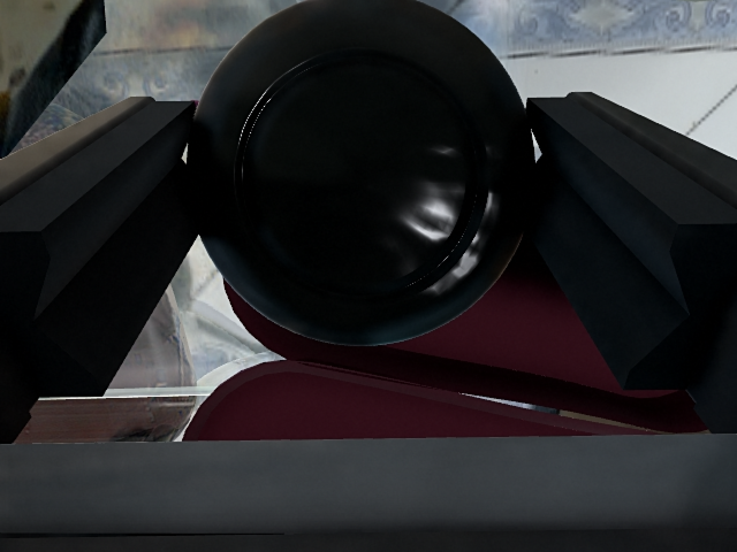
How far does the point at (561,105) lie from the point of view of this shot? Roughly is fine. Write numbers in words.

Nine centimetres.

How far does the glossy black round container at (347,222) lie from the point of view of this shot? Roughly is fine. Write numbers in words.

Nine centimetres.

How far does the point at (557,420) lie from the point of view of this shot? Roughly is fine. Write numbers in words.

Twenty centimetres.

